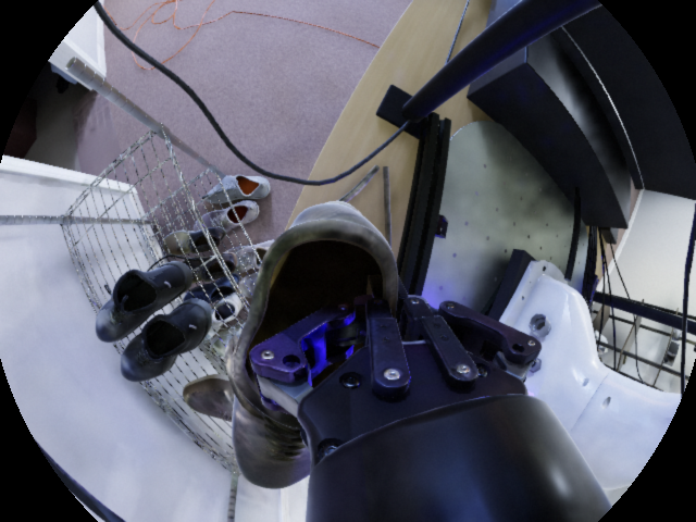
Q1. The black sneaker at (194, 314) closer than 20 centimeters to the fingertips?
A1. no

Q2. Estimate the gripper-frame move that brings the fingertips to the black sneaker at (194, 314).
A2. left 30.2 centimeters, down 14.5 centimeters, forward 18.9 centimeters

